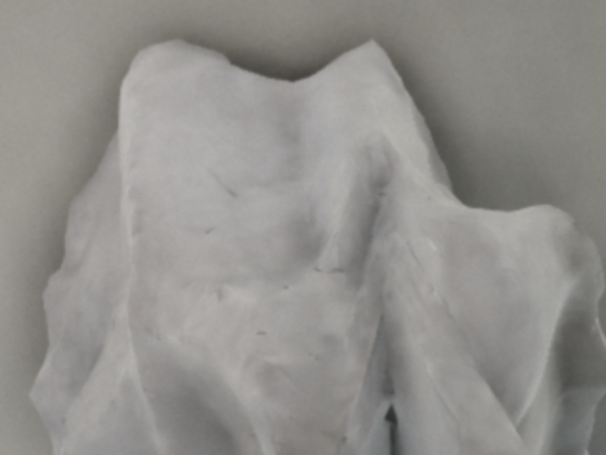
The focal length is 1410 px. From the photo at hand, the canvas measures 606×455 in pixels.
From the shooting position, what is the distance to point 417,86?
0.24 m

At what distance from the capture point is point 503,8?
0.23 meters

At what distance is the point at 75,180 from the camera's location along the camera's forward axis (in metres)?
0.24

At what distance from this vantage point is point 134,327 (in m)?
0.19

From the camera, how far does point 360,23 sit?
0.23m

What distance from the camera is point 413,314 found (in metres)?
0.17

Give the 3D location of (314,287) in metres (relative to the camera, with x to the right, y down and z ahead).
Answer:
(0.001, 0.008, 0.181)

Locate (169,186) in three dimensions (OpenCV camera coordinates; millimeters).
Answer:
(-19, -6, 199)

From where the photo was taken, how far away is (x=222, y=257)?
192 millimetres

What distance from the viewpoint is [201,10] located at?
0.23 metres

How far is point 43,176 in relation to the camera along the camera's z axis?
9.64 inches

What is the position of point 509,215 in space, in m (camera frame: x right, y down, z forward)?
(0.026, -0.001, 0.178)
